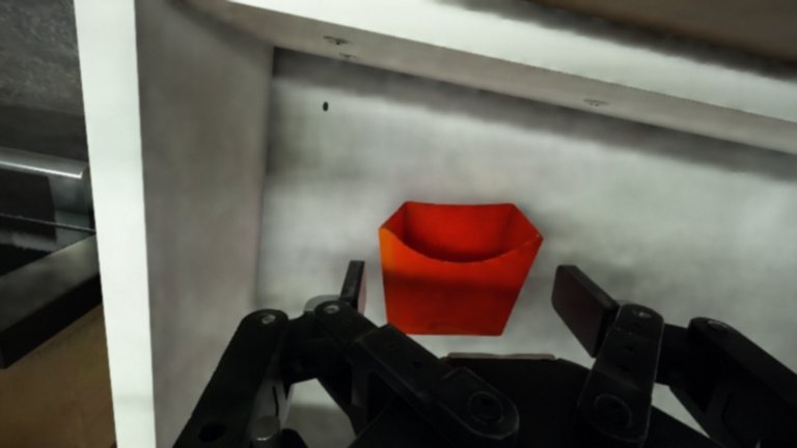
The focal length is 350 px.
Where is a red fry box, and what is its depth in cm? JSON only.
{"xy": [423, 248], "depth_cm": 19.3}
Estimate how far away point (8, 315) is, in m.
0.197
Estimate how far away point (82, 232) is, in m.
0.296
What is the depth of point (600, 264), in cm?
20.1
